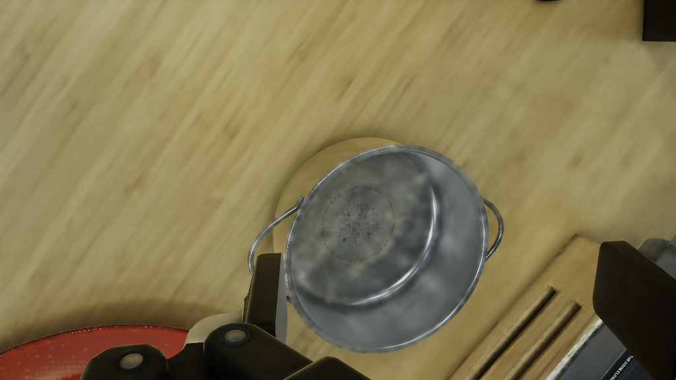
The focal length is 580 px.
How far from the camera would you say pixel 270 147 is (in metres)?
0.337

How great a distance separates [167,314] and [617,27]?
348 millimetres

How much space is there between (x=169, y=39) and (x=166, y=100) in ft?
0.105

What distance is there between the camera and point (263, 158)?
33.7 centimetres

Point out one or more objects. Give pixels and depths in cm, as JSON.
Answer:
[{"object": "small silver pot", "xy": [360, 207], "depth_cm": 36.3}]

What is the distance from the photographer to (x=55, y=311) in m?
0.321

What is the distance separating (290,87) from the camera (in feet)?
1.089

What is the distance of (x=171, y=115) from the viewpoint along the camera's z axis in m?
0.315

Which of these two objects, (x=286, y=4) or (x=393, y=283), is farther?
(x=393, y=283)

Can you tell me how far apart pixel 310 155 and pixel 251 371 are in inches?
9.90

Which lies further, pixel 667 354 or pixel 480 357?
pixel 480 357

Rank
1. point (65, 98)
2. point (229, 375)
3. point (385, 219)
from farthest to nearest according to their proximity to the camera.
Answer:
point (385, 219) > point (65, 98) > point (229, 375)

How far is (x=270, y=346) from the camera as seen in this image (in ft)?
0.352

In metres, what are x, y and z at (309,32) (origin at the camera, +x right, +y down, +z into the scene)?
(-0.016, -0.089, 0.327)

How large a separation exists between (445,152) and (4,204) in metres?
0.256

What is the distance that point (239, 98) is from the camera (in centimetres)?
32.4

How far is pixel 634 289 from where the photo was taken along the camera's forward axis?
14.1 cm

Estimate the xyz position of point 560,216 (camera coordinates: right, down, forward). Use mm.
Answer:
(161, 19, 418)
